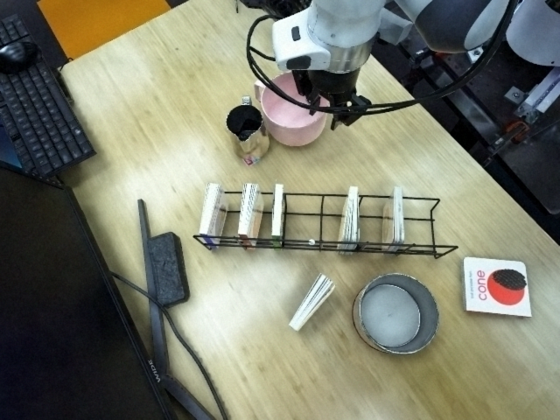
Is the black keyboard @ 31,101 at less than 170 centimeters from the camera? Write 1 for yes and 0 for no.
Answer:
1
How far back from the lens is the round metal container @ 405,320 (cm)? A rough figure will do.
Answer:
57 centimeters
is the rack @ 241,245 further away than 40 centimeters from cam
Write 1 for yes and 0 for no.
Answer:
1
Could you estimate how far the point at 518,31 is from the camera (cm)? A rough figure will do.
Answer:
71 centimeters
